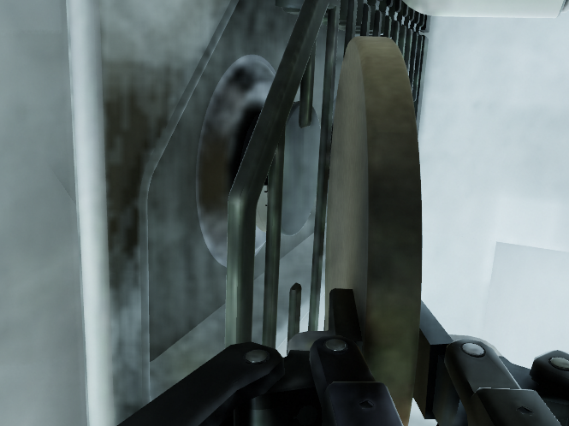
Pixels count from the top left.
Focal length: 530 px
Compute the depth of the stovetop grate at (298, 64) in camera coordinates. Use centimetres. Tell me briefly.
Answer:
23 centimeters, roughly.
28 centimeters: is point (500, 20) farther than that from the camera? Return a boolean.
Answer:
true
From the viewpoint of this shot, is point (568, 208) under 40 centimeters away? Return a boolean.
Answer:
false
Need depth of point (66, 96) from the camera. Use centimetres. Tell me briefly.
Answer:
Around 17 centimeters.
